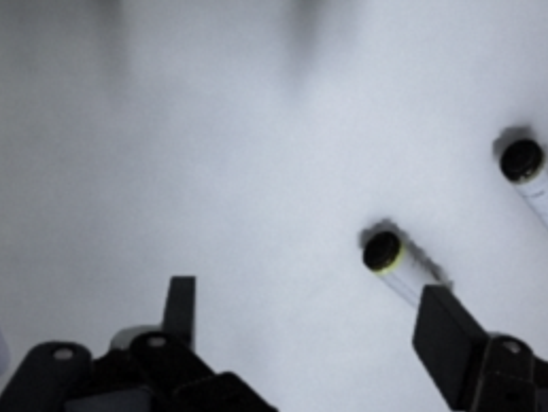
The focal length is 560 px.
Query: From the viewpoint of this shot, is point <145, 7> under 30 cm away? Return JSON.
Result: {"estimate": true}
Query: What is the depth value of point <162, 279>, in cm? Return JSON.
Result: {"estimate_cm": 32.7}
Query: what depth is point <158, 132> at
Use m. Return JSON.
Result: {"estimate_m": 0.261}
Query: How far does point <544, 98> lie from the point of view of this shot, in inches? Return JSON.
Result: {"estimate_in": 9.9}
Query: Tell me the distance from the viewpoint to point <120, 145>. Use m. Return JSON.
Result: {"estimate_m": 0.264}
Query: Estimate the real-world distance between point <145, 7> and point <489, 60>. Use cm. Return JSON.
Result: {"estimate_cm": 15.1}
